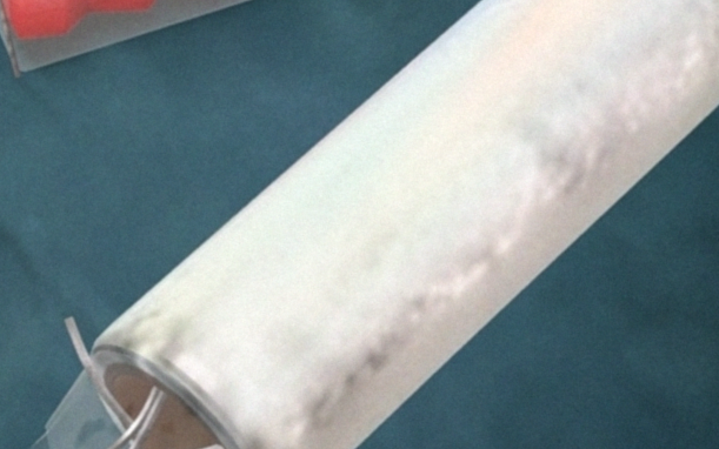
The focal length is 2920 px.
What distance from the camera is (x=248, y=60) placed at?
56.9cm

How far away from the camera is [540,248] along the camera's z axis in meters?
0.42

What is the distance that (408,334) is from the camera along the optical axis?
1.343 ft

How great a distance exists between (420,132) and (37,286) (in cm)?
14.4

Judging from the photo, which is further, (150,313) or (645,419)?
(645,419)

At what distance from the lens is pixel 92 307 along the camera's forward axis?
540 mm

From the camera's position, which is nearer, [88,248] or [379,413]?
[379,413]

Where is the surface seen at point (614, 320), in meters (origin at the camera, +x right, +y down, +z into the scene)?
(0.047, 0.018, 0.537)

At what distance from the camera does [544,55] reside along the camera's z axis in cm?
42.6

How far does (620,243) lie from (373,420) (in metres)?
0.14

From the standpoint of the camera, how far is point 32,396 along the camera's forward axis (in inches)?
20.88

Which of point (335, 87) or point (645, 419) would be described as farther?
point (335, 87)

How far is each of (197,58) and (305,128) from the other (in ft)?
0.09

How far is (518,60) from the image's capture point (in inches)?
16.74

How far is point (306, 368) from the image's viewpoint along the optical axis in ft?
1.31

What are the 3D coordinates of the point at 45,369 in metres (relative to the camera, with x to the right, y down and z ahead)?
(-0.057, 0.027, 0.533)

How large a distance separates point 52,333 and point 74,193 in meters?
0.03
